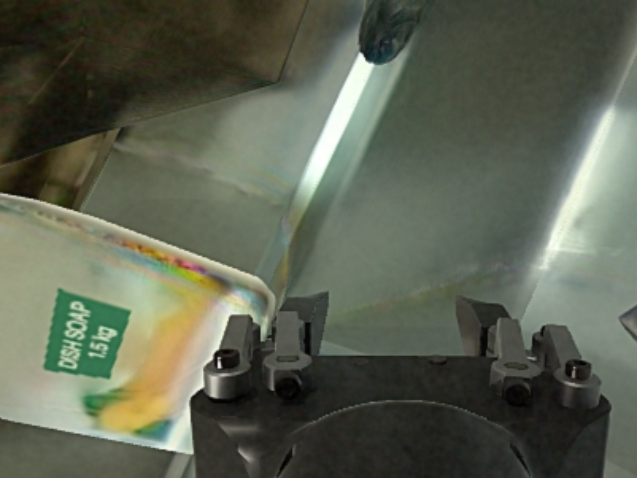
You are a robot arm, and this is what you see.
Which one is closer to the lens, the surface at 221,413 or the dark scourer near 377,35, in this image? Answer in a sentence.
Between the surface at 221,413 and the dark scourer near 377,35, the lens is nearest to the surface at 221,413.
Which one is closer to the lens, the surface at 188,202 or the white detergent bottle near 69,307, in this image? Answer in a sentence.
Between the surface at 188,202 and the white detergent bottle near 69,307, the lens is nearest to the white detergent bottle near 69,307.
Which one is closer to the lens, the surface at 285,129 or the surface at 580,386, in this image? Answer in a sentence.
Between the surface at 285,129 and the surface at 580,386, the lens is nearest to the surface at 580,386.
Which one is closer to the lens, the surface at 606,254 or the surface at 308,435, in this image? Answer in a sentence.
Between the surface at 606,254 and the surface at 308,435, the lens is nearest to the surface at 308,435.
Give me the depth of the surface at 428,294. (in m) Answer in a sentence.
Along the camera's viewing axis, the surface at 428,294 is 0.495 m out.
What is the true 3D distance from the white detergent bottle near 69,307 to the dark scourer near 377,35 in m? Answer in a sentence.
A straight line from the white detergent bottle near 69,307 to the dark scourer near 377,35 would be 0.309 m long.
